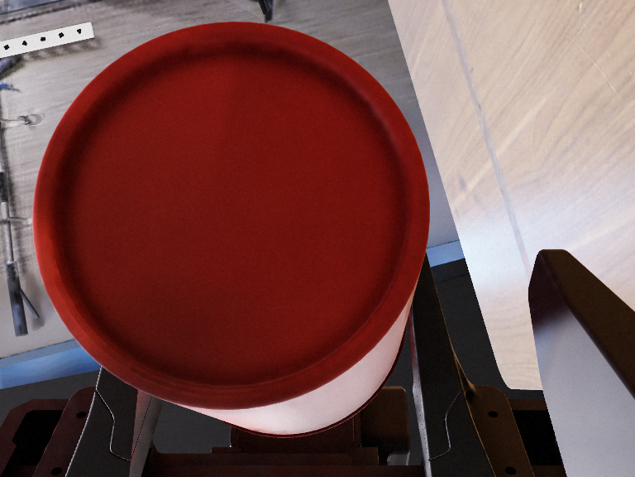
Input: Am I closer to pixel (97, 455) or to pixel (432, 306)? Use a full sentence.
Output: Of pixel (432, 306) and pixel (97, 455), the fingertips are closer to pixel (432, 306).
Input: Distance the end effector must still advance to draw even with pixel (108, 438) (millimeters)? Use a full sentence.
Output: The fingertips would draw even with pixel (108, 438) after a forward move of 25 millimetres.
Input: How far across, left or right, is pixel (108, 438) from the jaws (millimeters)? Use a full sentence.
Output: Laterally, pixel (108, 438) lies away from the gripper tips by 45 millimetres left.
